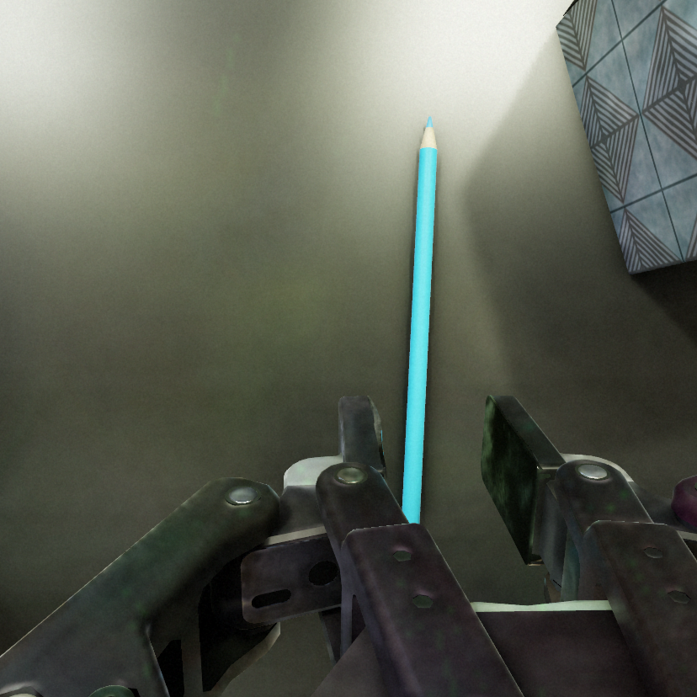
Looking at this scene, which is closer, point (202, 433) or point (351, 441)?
point (351, 441)

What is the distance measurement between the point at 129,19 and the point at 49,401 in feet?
0.525

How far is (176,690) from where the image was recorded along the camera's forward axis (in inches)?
3.95

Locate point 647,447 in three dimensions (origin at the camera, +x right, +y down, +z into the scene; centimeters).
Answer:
(12.5, 4.1, 30.3)

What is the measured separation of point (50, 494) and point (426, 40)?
0.242 m

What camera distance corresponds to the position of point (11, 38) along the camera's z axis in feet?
0.913

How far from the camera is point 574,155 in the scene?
0.989 feet

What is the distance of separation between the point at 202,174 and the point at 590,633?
0.239 metres

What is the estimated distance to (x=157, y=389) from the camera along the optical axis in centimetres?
28.3

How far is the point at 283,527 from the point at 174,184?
0.202m

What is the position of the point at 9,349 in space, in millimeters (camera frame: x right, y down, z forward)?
(-135, 0, 277)

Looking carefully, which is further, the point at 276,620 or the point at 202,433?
the point at 202,433

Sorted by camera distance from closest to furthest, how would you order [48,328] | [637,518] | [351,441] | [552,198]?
[637,518]
[351,441]
[48,328]
[552,198]

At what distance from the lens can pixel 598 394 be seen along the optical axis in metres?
0.301

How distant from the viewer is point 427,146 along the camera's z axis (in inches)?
11.33

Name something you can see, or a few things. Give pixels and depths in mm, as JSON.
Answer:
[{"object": "thin blue rod", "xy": [428, 209], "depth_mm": 287}]

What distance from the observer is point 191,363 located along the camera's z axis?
11.19 inches

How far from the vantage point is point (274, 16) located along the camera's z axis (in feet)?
0.949
